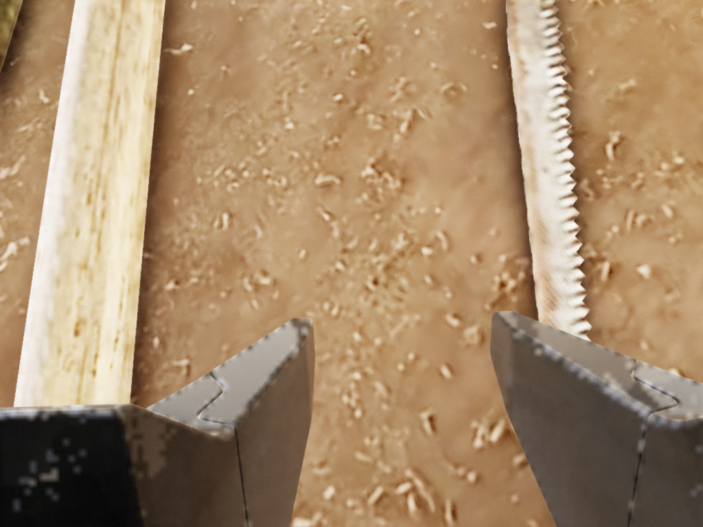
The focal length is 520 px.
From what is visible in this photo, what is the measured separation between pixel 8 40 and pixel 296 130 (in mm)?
146

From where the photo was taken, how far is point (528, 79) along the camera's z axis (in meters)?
0.190

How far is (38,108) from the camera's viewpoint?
23.6 centimetres

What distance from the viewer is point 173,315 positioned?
195 millimetres

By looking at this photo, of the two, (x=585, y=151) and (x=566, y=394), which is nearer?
(x=566, y=394)

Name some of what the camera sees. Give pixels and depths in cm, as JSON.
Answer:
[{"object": "light tan bamboo stick", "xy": [96, 218], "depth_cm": 17.4}, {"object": "pruning saw", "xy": [539, 138], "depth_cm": 18.4}]

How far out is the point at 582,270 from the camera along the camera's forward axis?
0.176 meters

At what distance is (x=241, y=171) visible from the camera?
0.209 metres

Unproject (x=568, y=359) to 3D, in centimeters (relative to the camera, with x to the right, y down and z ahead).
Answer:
(3.3, 1.4, 7.9)

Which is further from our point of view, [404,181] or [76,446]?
[404,181]

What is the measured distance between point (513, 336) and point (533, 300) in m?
0.085

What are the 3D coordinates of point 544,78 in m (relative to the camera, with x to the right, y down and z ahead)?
(0.070, -0.067, 0.189)

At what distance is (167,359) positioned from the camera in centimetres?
19.0

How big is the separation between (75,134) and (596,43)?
0.639 ft

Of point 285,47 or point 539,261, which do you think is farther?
point 285,47

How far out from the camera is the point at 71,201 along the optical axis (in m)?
0.174

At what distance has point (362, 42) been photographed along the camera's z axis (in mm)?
218

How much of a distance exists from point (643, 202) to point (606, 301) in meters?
0.038
